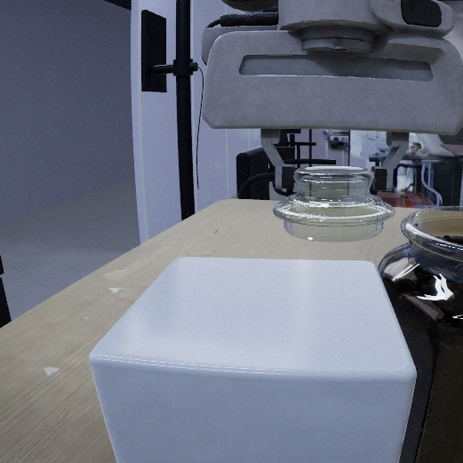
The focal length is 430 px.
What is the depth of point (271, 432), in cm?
6.8
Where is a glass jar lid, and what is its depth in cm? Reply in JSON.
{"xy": [309, 211], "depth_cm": 30.7}
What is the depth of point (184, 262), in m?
0.11
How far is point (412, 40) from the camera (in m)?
0.28
